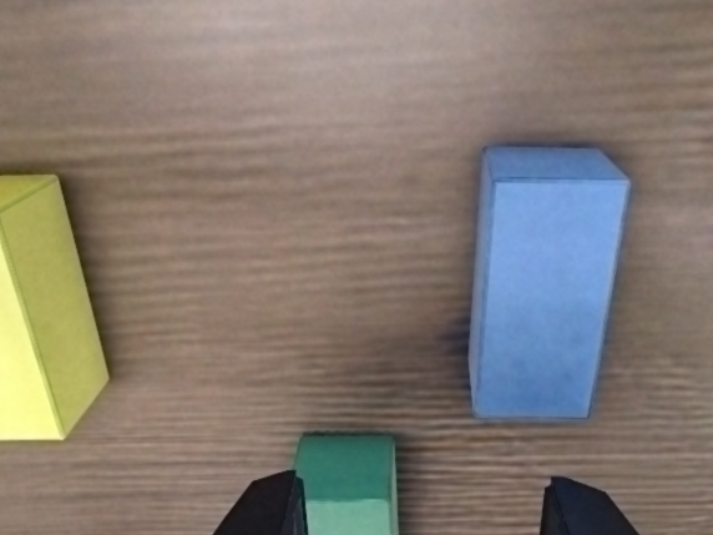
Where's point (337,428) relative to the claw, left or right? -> Going by the photo, left.
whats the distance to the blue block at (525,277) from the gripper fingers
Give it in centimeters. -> roughly 5.5 centimeters
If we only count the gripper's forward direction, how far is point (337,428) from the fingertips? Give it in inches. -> About 2.1 inches, forward only.
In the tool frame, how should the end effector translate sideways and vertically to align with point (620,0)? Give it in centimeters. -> The gripper should go 4.3 centimeters to the right and 9.8 centimeters up.
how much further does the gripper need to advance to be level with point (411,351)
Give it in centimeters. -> Something like 5.3 centimeters.
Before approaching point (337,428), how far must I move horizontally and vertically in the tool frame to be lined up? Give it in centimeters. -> To center point (337,428) on the tool axis, the gripper moves 2.6 centimeters to the left and 1.8 centimeters down.
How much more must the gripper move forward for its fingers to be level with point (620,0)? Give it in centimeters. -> Around 5.4 centimeters to go.
